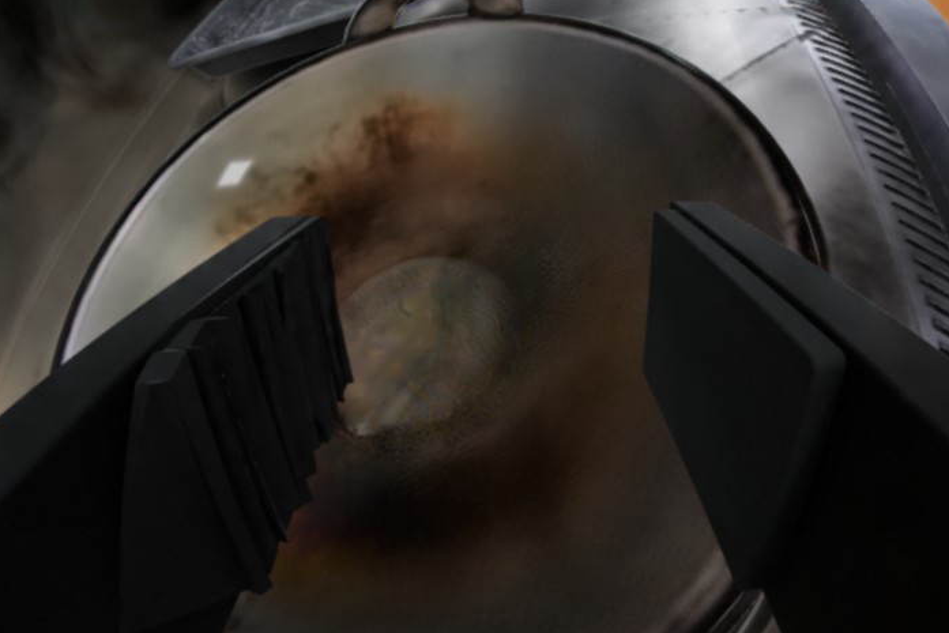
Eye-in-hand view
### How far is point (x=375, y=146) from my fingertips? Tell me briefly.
It measures 24.3cm.

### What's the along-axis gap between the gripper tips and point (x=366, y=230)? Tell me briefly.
20.9cm in the pointing direction.

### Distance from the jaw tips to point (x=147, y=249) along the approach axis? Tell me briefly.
Approximately 17.3cm.

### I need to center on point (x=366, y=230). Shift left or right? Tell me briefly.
The answer is left.

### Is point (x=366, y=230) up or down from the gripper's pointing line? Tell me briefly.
It's down in the gripper's frame.

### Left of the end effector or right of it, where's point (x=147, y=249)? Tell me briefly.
Left, as far as I can tell.

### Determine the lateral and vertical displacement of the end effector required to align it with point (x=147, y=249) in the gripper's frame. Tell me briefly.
Move 19.2cm left and 4.5cm down.

